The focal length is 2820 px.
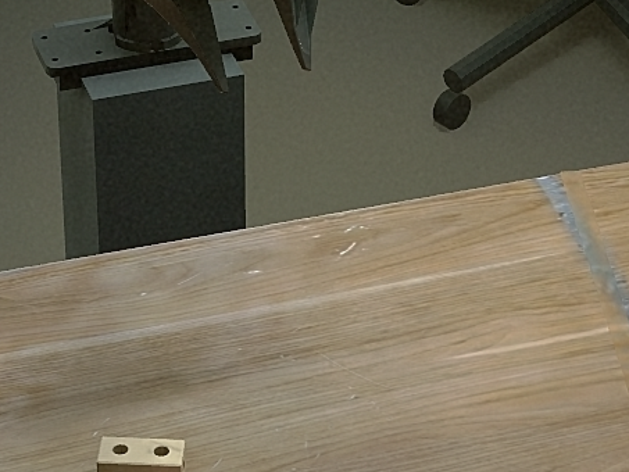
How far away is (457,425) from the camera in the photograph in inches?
82.73

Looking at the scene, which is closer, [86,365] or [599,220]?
[86,365]

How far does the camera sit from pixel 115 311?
2.22m

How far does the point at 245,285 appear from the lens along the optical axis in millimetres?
2248

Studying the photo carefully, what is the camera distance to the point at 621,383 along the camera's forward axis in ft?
7.04

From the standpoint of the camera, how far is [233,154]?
2.56m

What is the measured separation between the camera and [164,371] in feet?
7.07

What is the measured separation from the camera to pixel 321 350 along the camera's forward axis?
2.18 m

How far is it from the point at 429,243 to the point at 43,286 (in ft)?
1.03

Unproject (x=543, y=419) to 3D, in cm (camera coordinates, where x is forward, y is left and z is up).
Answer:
(210.7, -17.1, -13.8)

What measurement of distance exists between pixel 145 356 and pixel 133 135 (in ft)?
1.28

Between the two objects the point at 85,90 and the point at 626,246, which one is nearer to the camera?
the point at 626,246

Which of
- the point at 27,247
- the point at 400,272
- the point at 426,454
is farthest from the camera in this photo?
the point at 27,247

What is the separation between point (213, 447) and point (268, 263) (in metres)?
0.24

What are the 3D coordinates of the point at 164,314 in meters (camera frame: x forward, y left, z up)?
(2.215, 0.118, -0.062)

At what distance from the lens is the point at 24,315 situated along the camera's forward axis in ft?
7.26

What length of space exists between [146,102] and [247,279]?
306 mm

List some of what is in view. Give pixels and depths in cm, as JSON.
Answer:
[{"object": "wooden block", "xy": [135, 460], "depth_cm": 201.9}]
